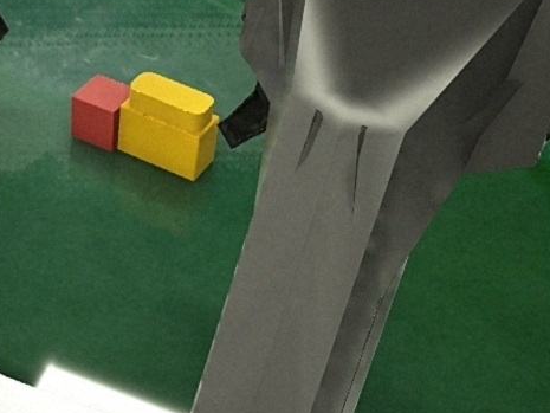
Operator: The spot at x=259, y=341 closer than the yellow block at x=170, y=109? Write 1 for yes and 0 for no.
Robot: 1
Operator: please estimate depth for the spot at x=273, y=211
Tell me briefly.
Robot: The depth of the spot at x=273, y=211 is 11.1 inches.
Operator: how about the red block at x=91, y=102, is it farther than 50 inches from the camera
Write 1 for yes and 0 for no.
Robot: 0
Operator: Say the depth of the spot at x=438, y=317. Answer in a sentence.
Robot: The spot at x=438, y=317 appears at a camera distance of 28.3 inches.
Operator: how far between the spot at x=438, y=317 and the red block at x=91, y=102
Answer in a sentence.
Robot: Measured point to point, the spot at x=438, y=317 and the red block at x=91, y=102 are 11.1 inches apart.
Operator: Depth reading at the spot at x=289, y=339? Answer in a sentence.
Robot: By my estimate, the spot at x=289, y=339 is 11.3 inches from the camera.
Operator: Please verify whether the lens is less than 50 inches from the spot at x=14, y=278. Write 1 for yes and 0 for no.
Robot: 1
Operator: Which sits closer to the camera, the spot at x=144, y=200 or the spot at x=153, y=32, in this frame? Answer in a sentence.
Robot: Measured from the camera, the closer of the spot at x=144, y=200 and the spot at x=153, y=32 is the spot at x=144, y=200.
